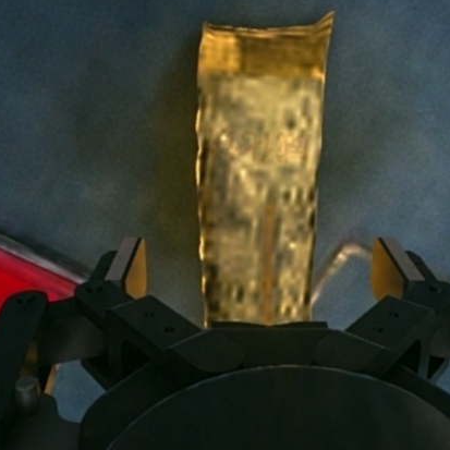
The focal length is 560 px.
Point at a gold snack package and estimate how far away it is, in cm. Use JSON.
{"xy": [246, 179], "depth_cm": 21.6}
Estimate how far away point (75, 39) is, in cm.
24.1
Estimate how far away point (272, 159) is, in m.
0.213
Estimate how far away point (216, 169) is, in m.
0.214
